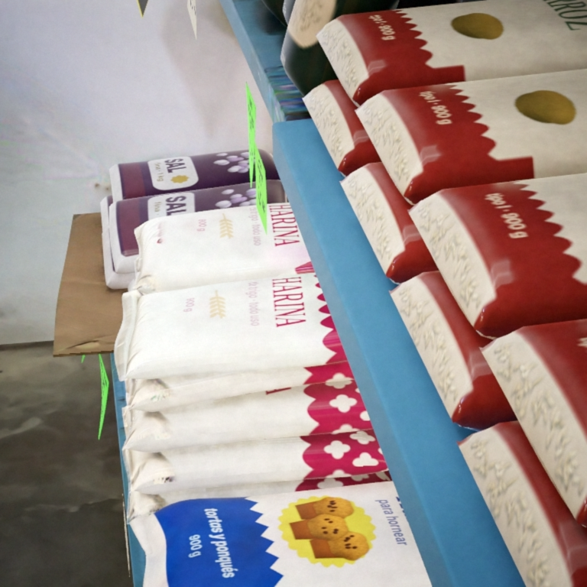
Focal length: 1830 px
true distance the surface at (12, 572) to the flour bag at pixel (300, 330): 0.51 m
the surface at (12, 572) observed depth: 1.79 m
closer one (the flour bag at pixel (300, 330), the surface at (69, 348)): the flour bag at pixel (300, 330)
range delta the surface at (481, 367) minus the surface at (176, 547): -0.67 m
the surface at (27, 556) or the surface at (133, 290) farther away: the surface at (27, 556)
